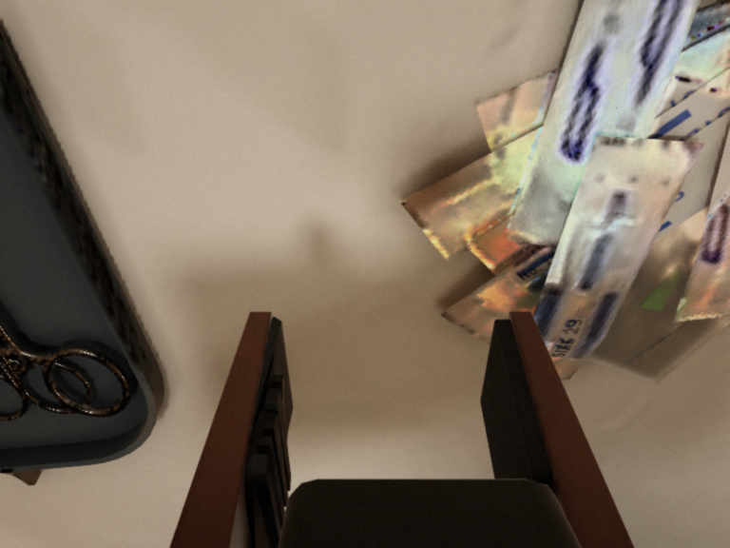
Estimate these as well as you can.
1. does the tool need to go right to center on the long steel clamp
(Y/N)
N.
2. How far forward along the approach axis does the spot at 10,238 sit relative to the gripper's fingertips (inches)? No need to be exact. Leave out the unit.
2
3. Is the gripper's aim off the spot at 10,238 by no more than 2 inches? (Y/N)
N.
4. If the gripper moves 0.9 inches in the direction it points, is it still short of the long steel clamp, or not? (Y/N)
Y.
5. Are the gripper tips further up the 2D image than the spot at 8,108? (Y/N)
N.
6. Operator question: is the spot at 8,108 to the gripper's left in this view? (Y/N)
Y.
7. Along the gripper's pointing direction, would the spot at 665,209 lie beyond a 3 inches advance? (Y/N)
N.
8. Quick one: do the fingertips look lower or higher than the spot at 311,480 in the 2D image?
Higher.
